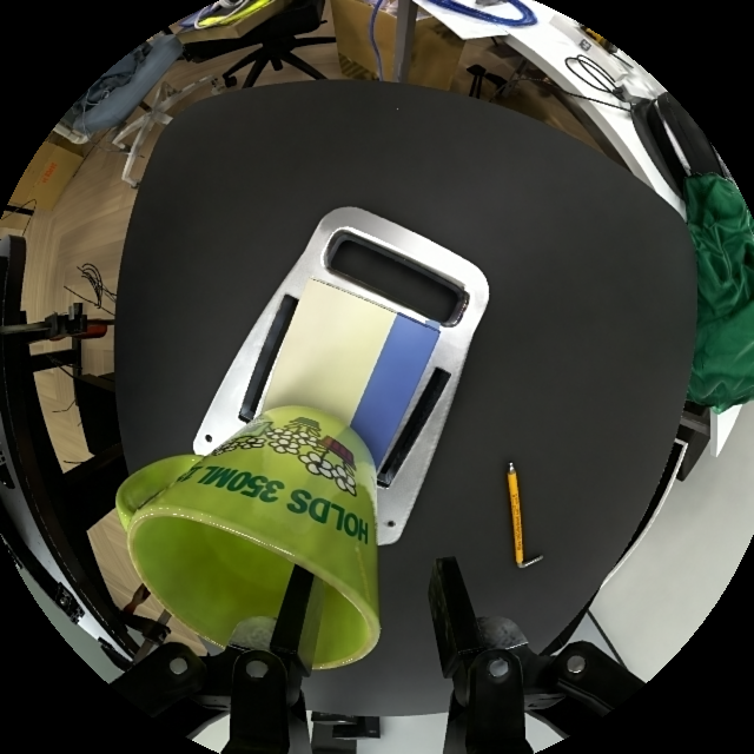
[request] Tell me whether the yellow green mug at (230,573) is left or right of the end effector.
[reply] Left, no doubt.
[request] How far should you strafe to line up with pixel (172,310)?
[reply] Close to 17.8 centimeters to the left.
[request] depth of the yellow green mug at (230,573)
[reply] Looks like 9.8 centimeters.
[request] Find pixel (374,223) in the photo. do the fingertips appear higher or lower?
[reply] In the photo, the fingertips appear lower than pixel (374,223).
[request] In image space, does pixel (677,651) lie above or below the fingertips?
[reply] In the image, pixel (677,651) is below the fingertips.
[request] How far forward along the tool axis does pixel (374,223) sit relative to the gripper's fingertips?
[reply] Approx. 11.5 centimeters.
